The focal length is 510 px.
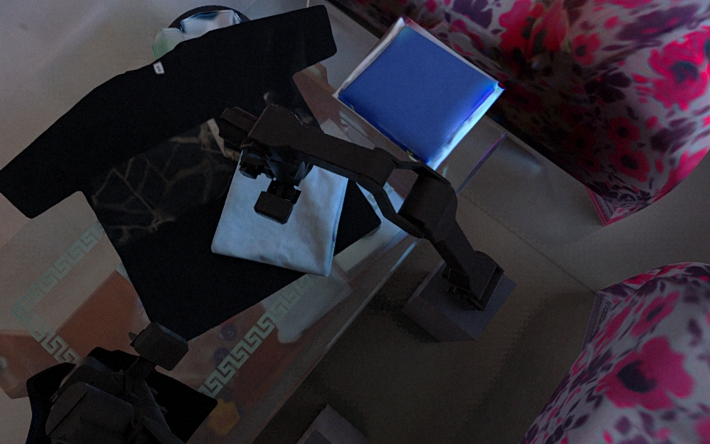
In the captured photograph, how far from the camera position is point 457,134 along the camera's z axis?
1070 millimetres

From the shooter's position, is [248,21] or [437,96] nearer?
[437,96]

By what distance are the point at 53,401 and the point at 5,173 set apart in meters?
0.695

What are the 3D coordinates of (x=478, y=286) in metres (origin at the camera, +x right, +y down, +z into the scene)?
(0.209, 0.108, 0.860)

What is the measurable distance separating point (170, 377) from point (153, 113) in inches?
21.65

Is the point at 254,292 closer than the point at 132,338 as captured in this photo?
No

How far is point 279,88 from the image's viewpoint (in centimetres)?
110.8

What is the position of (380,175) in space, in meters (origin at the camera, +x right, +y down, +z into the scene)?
(0.032, -0.058, 0.644)

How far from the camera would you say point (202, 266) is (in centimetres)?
101.6

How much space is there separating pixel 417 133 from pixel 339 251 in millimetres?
294

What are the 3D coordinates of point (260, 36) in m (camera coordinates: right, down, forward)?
(-0.212, -0.415, 1.139)

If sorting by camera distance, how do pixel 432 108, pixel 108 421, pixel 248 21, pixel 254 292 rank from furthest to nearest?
pixel 248 21, pixel 432 108, pixel 254 292, pixel 108 421

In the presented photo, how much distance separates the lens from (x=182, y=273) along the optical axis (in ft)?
3.322

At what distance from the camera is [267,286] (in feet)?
3.302

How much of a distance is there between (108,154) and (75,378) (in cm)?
62.0

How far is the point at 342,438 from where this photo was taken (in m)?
1.079

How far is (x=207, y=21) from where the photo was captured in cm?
132.1

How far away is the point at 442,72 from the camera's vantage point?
1.089 m

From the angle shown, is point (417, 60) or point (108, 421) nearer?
point (108, 421)

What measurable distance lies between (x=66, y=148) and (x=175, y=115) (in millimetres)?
236

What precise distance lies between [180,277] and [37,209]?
1.100ft

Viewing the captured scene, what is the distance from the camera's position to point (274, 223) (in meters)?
1.019

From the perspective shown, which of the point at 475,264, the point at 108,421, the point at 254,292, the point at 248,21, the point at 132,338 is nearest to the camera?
the point at 108,421
